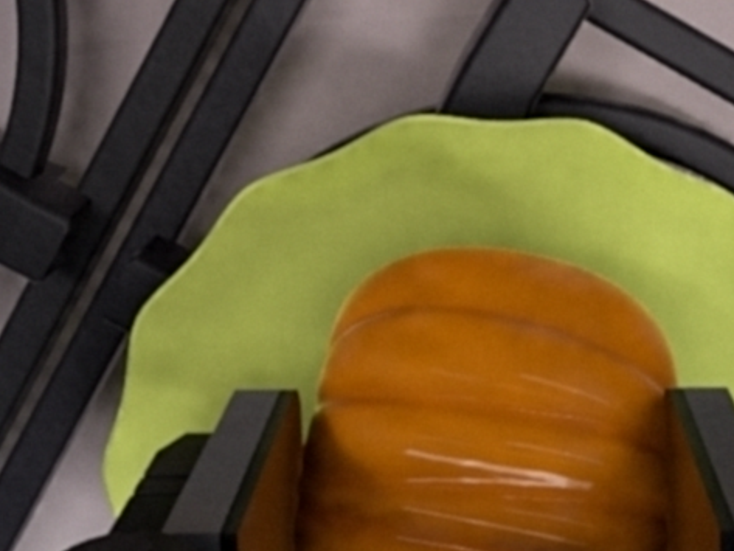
The z-distance from the camera to point <461, 421> is 6 inches.
The camera sees the orange pumpkin located at <500, 467> at a depth of 6 inches.
Of point <27, 391> and point <149, 379>, the one nearer the lens is point <149, 379>.
Point <311, 227> appears at a camera distance of 7 inches.
In this image, the depth of point <461, 95> is roughly 8 inches.
The scene depth at point <455, 129> is 7 inches.
Point <455, 129> and point <461, 421> sit about 2 inches from each other.
